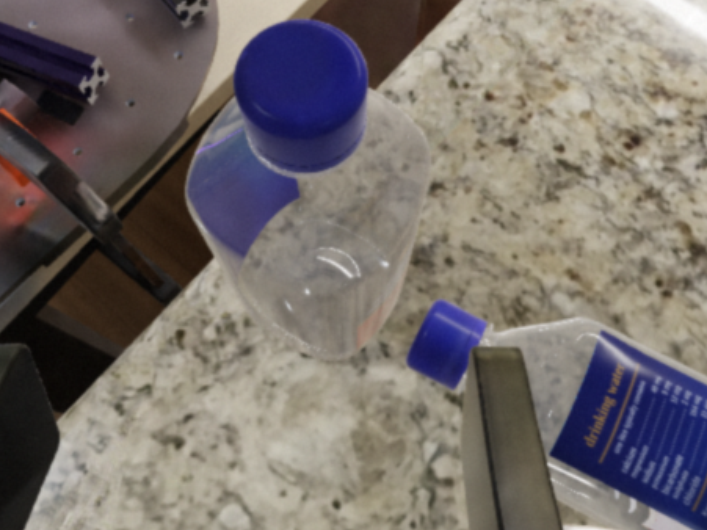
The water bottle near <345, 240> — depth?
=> 19.3 centimeters
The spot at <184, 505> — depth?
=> 30.5 centimeters
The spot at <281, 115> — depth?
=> 15.5 centimeters
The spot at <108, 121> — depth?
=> 40.5 centimeters
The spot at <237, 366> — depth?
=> 32.1 centimeters
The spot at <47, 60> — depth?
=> 39.4 centimeters
